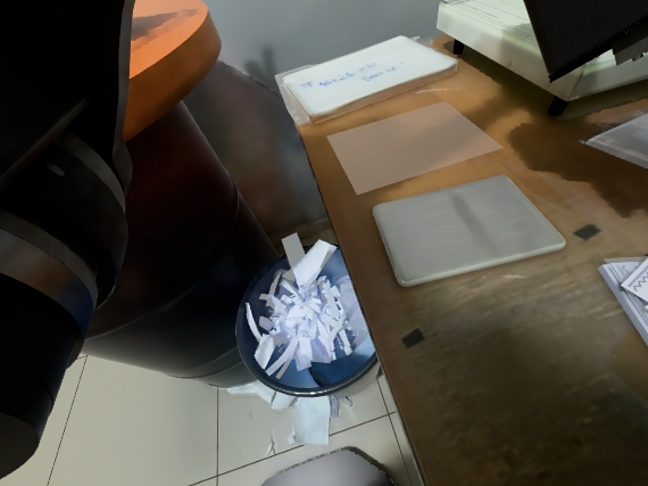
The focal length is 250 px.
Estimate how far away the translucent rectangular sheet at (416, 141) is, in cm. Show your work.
True size: about 19.5 cm
Edges: (342, 165), (472, 123)
Size in the image = sqrt((472 - 342)^2 + (165 - 123)^2) = 137 px
Distance from the camera = focal length * true size / size in the image = 250 * 19.5 / 137 = 35.6 cm
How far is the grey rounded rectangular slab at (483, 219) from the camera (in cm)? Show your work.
True size: about 14.7 cm
Edges: (391, 242), (534, 207)
Size in the image = sqrt((534 - 391)^2 + (242 - 207)^2) = 147 px
Distance from the camera = focal length * true size / size in the image = 250 * 14.7 / 147 = 25.0 cm
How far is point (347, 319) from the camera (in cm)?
60.6
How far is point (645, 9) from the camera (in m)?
0.117
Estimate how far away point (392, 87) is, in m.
0.410
